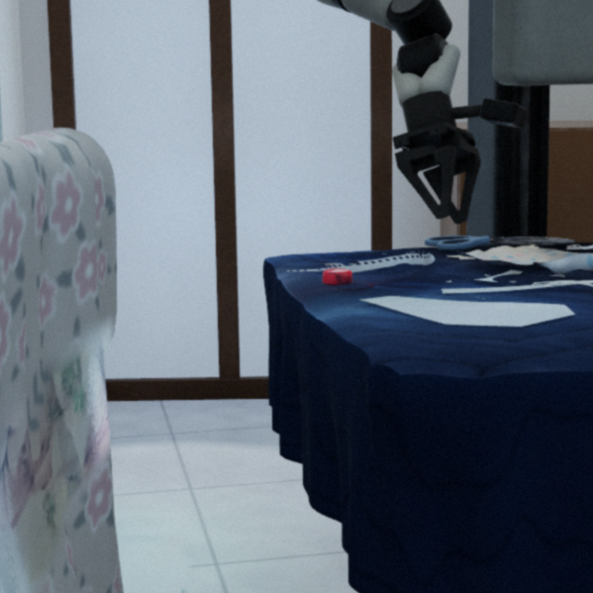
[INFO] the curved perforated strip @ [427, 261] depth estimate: 161 cm
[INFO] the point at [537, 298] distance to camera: 137 cm
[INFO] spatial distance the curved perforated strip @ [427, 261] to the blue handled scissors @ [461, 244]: 13 cm
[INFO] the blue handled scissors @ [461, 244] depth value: 172 cm
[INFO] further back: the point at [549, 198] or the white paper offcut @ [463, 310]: The point at [549, 198]
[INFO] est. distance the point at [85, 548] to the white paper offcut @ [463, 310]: 54 cm
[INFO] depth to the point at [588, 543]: 111 cm
